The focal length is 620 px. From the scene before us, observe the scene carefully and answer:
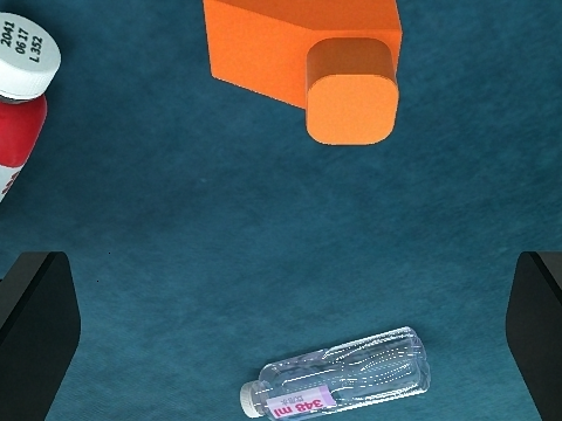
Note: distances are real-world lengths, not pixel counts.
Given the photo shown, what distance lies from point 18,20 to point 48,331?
25.0cm

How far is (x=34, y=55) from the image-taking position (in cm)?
30.5

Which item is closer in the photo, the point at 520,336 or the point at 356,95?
the point at 520,336

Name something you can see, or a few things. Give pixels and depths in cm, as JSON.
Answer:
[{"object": "clear plastic water bottle", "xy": [299, 380], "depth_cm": 56.4}]

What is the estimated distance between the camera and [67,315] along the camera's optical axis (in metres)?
0.12

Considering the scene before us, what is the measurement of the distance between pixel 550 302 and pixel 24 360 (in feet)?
0.28

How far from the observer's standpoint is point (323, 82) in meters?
0.18

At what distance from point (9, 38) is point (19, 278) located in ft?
0.77

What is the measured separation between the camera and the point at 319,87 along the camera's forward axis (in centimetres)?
18.3

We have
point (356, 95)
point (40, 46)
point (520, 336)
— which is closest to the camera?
point (520, 336)

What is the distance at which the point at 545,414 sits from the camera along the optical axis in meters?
0.10

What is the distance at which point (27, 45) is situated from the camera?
1.002 ft

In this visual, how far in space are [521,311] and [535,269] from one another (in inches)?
0.43

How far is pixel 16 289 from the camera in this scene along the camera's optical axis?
0.10m

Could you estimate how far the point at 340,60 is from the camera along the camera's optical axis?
0.607 feet

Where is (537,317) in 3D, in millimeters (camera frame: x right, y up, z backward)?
(45, -19, -107)

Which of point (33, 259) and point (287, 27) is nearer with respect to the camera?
point (33, 259)

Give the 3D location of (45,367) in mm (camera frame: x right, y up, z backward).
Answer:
(-41, -27, -107)
